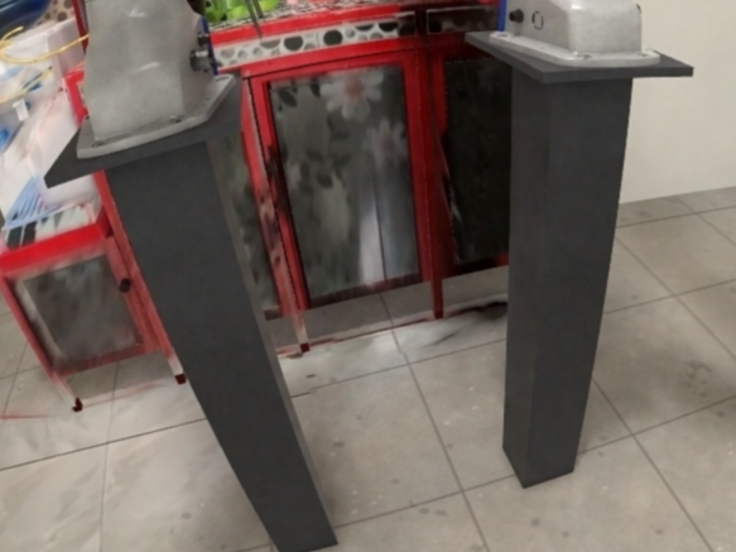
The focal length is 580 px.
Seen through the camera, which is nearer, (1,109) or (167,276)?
(167,276)

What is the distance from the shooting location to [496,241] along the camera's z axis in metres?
1.450

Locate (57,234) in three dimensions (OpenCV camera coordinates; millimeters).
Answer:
(-708, -110, 1193)

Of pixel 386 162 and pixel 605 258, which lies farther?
pixel 386 162

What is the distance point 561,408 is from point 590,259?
12.16 inches

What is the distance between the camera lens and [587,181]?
70.1 centimetres

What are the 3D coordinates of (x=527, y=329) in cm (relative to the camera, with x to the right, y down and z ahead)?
(24.7, 8.1, 87.0)

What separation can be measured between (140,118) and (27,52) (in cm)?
74.3

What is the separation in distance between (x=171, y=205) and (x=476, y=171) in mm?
875

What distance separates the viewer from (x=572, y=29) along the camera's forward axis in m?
0.563

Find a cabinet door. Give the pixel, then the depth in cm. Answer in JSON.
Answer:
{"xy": [341, 176], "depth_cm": 127.0}

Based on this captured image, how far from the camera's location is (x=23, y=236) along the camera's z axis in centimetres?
117.2

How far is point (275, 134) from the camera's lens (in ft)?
3.880

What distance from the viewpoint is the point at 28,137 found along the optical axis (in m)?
1.110

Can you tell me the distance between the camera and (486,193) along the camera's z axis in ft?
4.488

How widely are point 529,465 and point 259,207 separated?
0.784m

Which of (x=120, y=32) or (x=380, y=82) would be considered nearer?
(x=120, y=32)

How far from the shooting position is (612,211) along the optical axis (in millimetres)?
735
